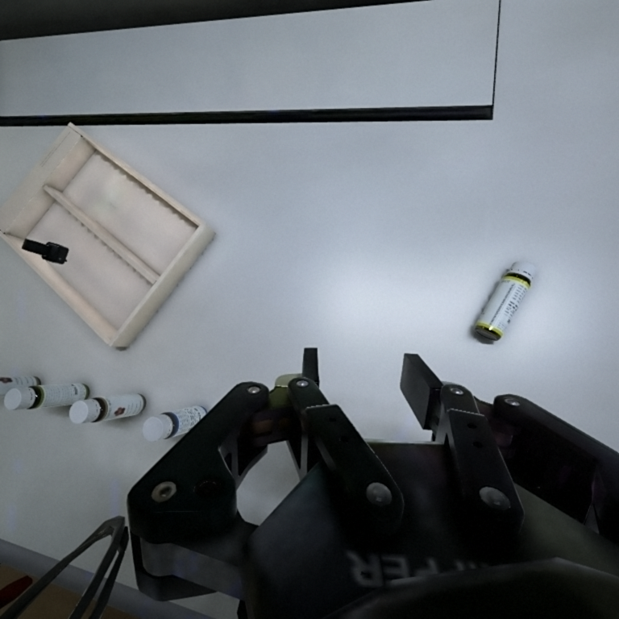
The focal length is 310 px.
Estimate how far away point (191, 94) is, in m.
0.438
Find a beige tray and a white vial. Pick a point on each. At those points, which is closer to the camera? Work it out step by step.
Beige tray: pixel (94, 192), depth: about 43.8 cm
White vial: pixel (506, 288), depth: about 29.0 cm
Depths: 29.0 < 43.8
Answer: white vial
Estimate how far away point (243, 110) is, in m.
0.415
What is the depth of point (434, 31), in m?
0.381
